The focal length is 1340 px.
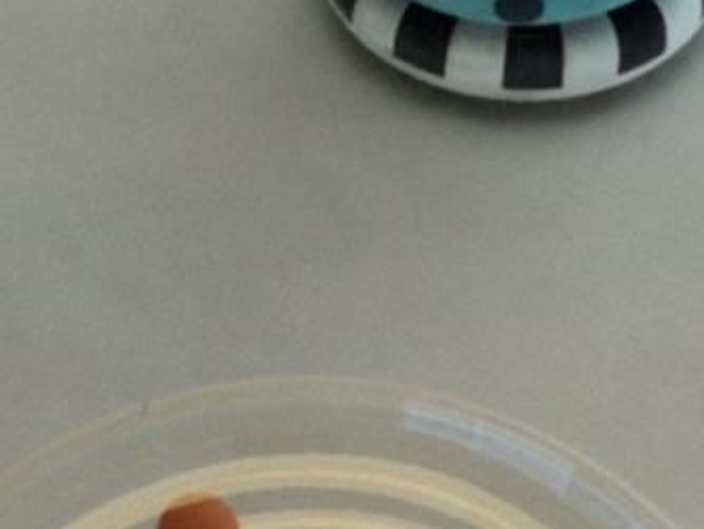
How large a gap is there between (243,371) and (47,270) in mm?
54

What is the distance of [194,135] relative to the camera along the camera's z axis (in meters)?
0.33

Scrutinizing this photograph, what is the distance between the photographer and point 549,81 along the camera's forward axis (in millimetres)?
313

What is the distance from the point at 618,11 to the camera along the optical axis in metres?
0.31

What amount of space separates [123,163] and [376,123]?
62mm

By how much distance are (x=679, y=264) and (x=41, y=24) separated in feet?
0.57

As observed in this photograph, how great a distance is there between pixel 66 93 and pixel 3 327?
6.8 cm

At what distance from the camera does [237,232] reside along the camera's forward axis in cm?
31.2

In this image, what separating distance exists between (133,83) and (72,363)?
8.0 cm

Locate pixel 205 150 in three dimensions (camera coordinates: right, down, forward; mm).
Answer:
(-36, -28, 325)

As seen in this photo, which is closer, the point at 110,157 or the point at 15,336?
the point at 15,336

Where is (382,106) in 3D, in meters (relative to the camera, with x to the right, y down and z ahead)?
(0.008, -0.039, 0.331)

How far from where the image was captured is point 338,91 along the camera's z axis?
334 mm

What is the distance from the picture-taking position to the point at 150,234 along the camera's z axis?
31.2 centimetres

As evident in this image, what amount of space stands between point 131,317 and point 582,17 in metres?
0.12

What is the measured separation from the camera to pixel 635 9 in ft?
1.02

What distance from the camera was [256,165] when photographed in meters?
0.32

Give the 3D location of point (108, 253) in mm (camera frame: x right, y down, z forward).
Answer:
(-56, -2, 310)

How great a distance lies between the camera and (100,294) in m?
0.30
